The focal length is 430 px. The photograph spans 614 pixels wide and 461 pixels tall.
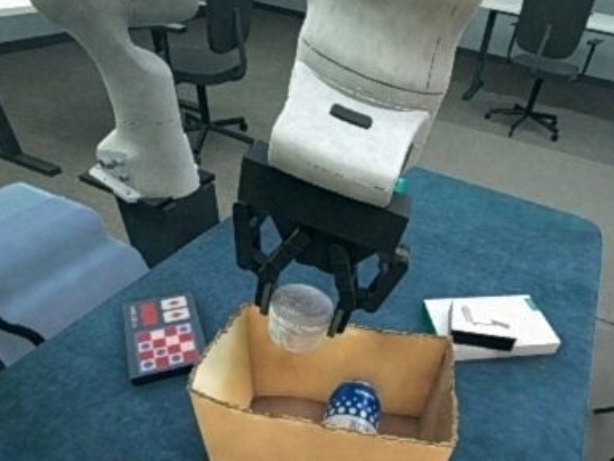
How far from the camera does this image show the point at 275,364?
1.661 ft

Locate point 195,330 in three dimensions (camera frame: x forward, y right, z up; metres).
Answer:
(0.614, -0.148, -0.151)

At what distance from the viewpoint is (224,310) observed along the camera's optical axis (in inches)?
26.63

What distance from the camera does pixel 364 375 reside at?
479 millimetres

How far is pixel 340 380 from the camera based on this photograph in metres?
0.492

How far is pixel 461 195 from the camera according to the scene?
1.017 m

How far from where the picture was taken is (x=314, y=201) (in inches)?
9.28

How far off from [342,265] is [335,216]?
0.312 feet

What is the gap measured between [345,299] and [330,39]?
18.4cm

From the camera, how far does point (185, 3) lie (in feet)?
2.759

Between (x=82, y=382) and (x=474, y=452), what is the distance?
50.2 cm

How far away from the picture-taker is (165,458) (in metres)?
0.468

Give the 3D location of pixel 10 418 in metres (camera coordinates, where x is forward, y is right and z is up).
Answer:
(0.519, -0.337, -0.228)

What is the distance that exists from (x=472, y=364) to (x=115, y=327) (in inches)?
20.46
